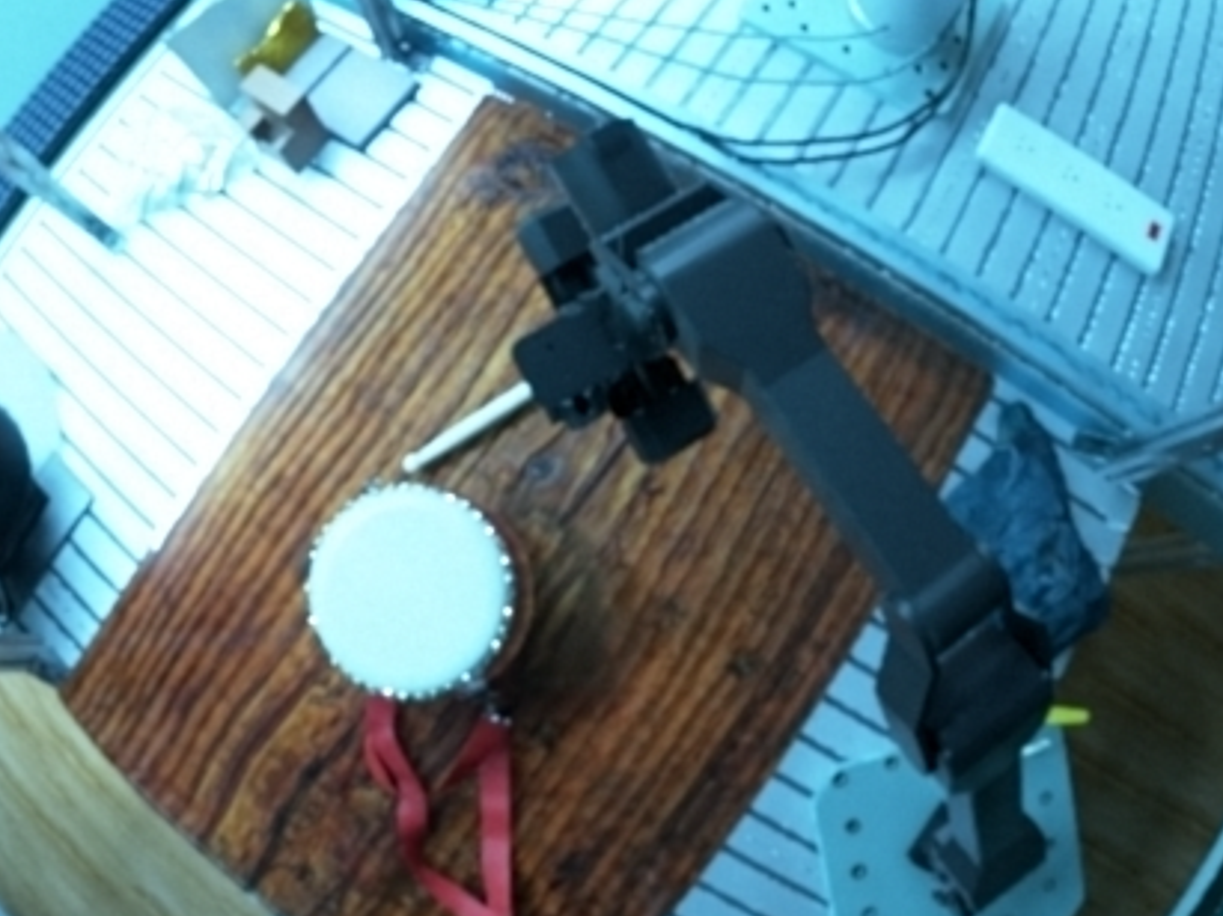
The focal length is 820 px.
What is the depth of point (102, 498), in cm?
74.4
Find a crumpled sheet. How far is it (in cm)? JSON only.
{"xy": [171, 144], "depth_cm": 82.7}
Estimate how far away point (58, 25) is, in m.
0.97
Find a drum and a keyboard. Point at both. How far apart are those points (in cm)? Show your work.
Drum: at (391, 566), depth ~ 59.1 cm
Keyboard: at (49, 108), depth ~ 90.5 cm
Offset in the image plane ~ 75.7 cm
Depth offset = 90.5 - 59.1 = 31.4 cm
Distance = sqrt(offset in the image plane**2 + depth offset**2) = sqrt(75.7**2 + 31.4**2) = 82.0 cm
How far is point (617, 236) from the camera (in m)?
0.42
